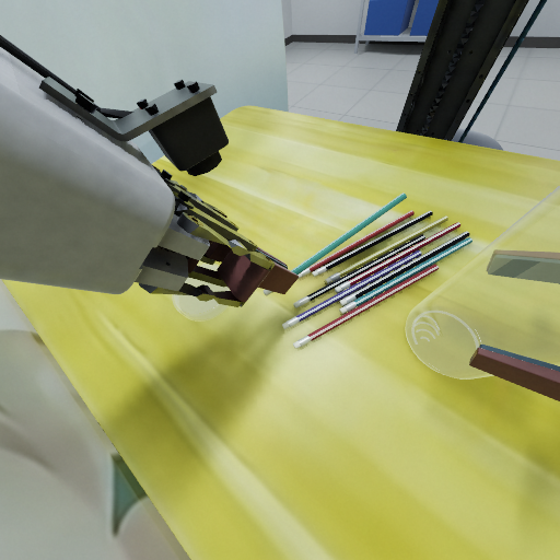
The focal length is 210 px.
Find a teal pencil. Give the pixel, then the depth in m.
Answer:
[370, 218], 0.207 m

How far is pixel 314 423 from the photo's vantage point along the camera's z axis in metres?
0.175

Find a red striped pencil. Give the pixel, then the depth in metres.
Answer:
(456, 225), 0.254 metres

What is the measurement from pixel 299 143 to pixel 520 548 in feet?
1.734

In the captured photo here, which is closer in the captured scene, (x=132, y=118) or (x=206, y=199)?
(x=132, y=118)

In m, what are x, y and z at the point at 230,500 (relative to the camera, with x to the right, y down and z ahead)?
(-0.038, 0.167, 0.156)

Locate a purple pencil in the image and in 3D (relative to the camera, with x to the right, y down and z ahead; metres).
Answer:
(393,268), at (0.128, -0.013, 0.234)

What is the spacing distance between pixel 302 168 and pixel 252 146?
0.452ft

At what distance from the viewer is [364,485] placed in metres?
0.153

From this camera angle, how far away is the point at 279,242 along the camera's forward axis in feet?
0.925

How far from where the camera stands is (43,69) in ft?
0.210

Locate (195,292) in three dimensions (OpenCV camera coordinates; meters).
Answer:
(-0.038, 0.006, 0.094)

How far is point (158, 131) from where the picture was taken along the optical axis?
2.75 inches

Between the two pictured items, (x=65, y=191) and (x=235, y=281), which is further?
(x=235, y=281)

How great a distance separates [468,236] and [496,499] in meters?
0.246

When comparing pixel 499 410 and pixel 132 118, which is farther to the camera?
pixel 499 410

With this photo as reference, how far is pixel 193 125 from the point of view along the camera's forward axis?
74mm

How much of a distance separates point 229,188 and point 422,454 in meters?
0.403

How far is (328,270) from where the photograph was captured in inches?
9.85

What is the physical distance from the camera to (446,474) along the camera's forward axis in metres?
0.151
